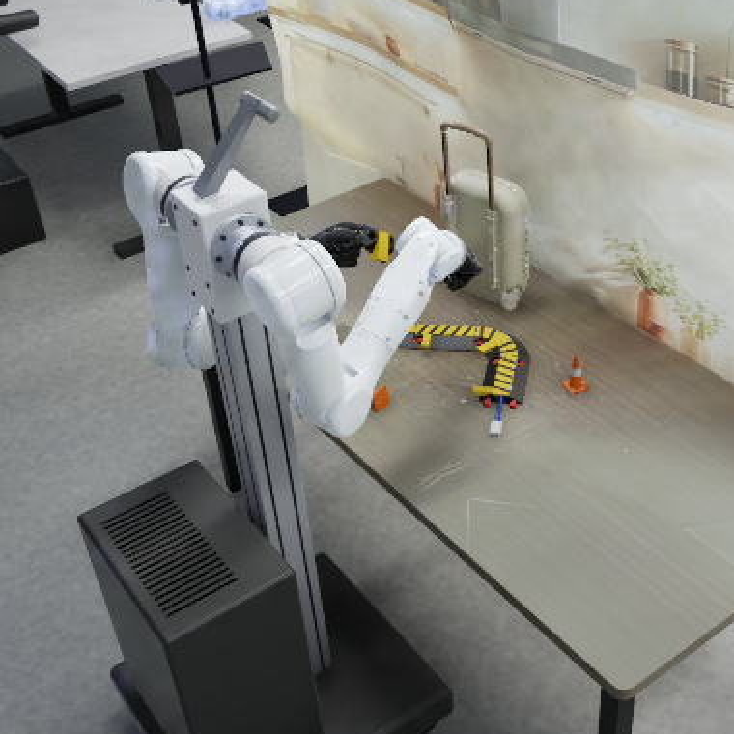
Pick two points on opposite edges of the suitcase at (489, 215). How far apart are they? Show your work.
Physical size ≈ 19.1 cm
Endpoints: (442, 215), (528, 215)
Size in the image = 528 - 442 = 86 px
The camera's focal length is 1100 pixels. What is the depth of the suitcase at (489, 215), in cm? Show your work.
Depth = focal length * physical size / size in the image = 1100 * 19.1 / 86 = 244.3 cm
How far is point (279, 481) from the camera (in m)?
2.07
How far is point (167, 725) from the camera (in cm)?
222.8
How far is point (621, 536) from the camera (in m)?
1.88
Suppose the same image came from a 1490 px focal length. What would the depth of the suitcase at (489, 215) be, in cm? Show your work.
Depth = focal length * physical size / size in the image = 1490 * 19.1 / 86 = 330.9 cm
